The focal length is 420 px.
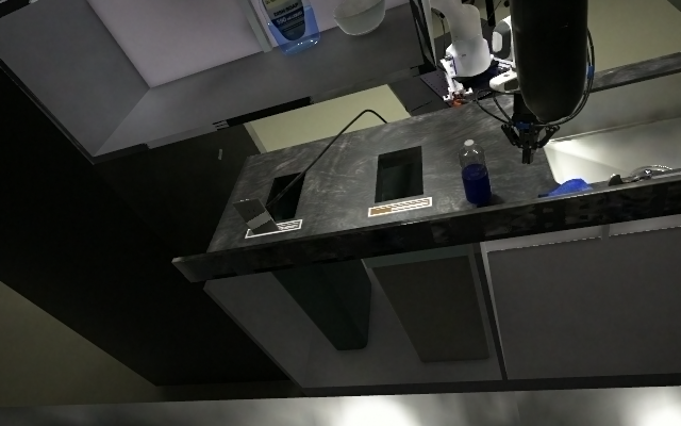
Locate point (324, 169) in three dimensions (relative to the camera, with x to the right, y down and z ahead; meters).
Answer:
(-0.057, -0.148, 1.463)

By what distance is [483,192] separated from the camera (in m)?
1.07

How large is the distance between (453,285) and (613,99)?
740mm

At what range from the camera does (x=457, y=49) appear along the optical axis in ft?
5.30

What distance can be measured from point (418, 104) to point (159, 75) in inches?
40.12

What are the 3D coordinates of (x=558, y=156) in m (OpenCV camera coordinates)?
(0.678, -0.177, 1.323)

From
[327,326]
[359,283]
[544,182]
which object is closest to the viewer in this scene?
[544,182]

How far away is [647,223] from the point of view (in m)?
1.69

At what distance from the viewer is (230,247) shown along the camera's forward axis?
1.34 meters

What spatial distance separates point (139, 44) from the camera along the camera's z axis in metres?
1.09

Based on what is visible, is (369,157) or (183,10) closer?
(183,10)

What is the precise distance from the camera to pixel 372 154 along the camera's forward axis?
1423 mm

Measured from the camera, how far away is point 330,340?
1.77 meters

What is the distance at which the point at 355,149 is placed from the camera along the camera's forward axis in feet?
4.86

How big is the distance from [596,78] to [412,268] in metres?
0.81

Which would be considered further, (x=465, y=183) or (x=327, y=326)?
(x=327, y=326)

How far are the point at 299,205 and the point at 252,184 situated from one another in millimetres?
275
